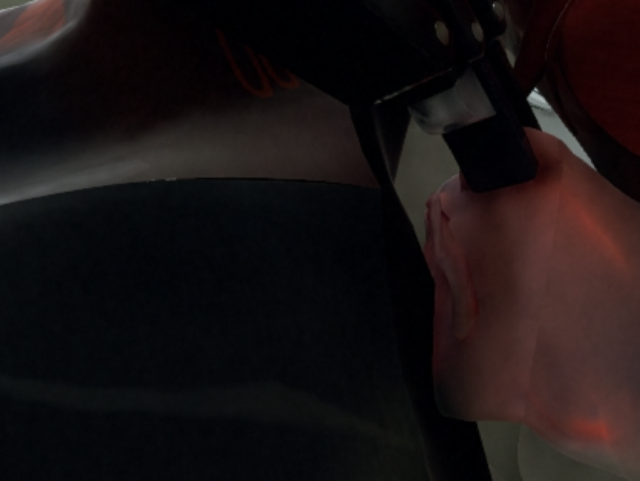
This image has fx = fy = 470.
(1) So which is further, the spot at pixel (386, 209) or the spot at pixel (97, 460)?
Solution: The spot at pixel (386, 209).
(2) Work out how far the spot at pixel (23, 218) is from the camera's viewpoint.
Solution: 0.105 metres.
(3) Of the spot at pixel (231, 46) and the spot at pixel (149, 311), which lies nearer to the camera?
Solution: The spot at pixel (149, 311).
